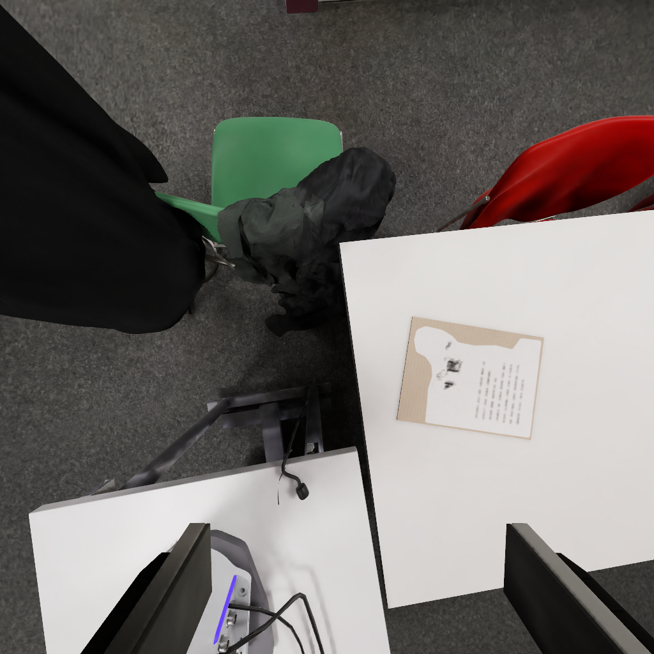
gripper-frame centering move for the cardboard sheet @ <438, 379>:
right by 8.8 inches / down by 2.5 inches
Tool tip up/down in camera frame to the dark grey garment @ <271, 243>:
up
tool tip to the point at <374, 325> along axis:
15.5 inches
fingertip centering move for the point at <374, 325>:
right by 3.6 inches / up by 1.9 inches
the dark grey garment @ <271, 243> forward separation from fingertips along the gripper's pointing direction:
14.4 inches
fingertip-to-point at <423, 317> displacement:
right by 7.6 inches / up by 2.5 inches / forward by 15.7 inches
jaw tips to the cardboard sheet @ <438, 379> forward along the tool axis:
15.2 inches
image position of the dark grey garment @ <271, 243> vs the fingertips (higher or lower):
higher
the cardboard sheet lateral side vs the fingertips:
right
